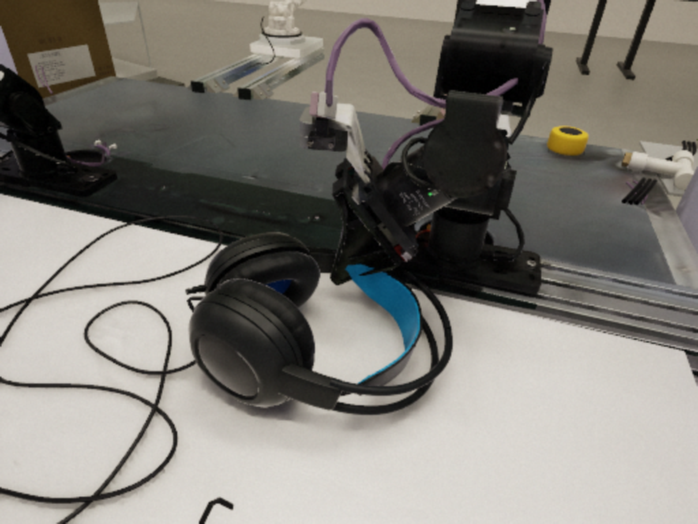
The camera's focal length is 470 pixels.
### What's the distance from my viewpoint to the white pipe fitting located at (641, 161)?
(A) 48 centimeters
(B) 79 centimeters
B

### Distance of the spot at (288, 287) from the lens?
(A) 30 centimeters
(B) 46 centimeters
B

### i need the depth for the black headphones located at (263, 294)
(A) 59 centimeters
(B) 21 centimeters
(C) 36 centimeters
(D) 13 centimeters
C

### Is the camera closer to the yellow cylinder located at (566, 145) than to the spot at (246, 216)?
(A) No
(B) Yes
A

### Please estimate how far the white pipe fitting located at (641, 161) lies from the spot at (510, 395).
(A) 28 centimeters
(B) 41 centimeters
(C) 59 centimeters
(D) 19 centimeters
C

### Which one is closer up, the spot at (94, 116) or the spot at (153, 259)?
(A) the spot at (94, 116)
(B) the spot at (153, 259)
B

### Which has the larger depth value, the spot at (529, 485) or the spot at (510, 395)?
(A) the spot at (510, 395)
(B) the spot at (529, 485)
A

### Find the distance between the spot at (574, 442) and the camera.
(A) 37 centimeters
(B) 18 centimeters
(C) 9 centimeters
A

